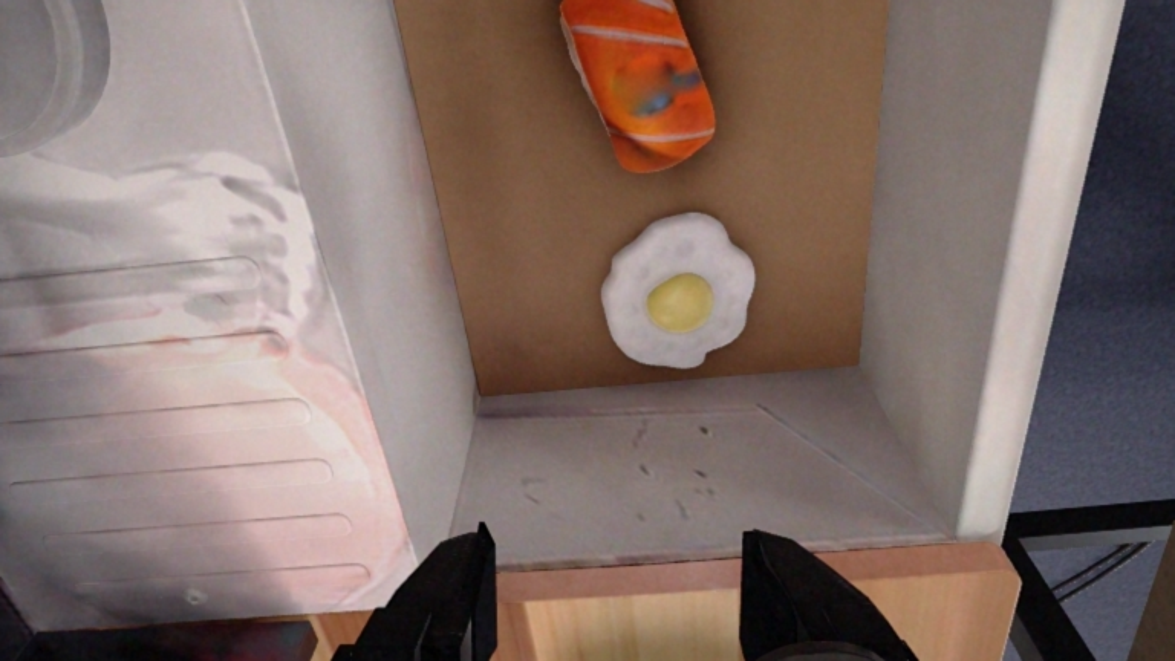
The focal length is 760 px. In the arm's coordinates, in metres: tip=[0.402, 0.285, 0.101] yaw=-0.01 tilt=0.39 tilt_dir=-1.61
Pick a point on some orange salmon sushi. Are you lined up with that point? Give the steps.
Orange salmon sushi: pixel (638, 117)
Spot straight below the gripper: (609, 301)
Error right in the picture ≈ 0.007 m
Error up in the picture ≈ 0.070 m
Picture right, in the arm's axes = (cos(yaw), sin(yaw)) = (cos(-0.01), sin(-0.01)) = (1.000, -0.010)
Picture up, in the arm's axes = (-sin(yaw), cos(yaw)) = (0.010, 1.000)
Move = error right * picture right + error up * picture up = 0.007 * (1.000, -0.010) + 0.070 * (0.010, 1.000) = (0.008, 0.070) m
Target = tip + move = (0.402, 0.285) + (0.008, 0.070) = (0.410, 0.355) m
Length of the move = sqrt(0.008^2 + 0.070^2) = 0.070 m
Lined up (within 0.02 m)? 0.070 >= 0.02, so no
